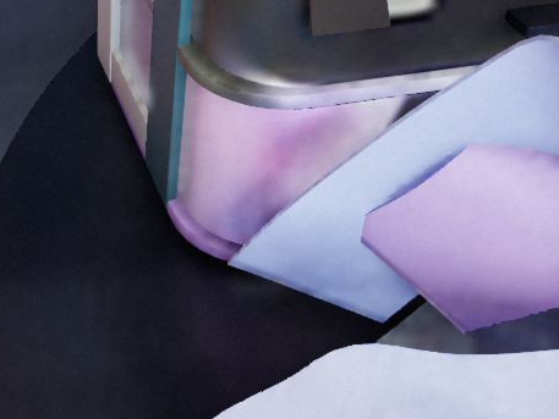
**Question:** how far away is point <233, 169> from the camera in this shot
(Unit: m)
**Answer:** ~0.292 metres

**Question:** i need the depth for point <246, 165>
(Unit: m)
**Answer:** ~0.290 metres

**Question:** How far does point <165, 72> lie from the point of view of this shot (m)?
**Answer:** ~0.301 metres

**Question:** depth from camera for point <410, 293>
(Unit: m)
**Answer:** ~0.269 metres

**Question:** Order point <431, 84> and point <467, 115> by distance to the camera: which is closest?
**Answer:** point <467, 115>

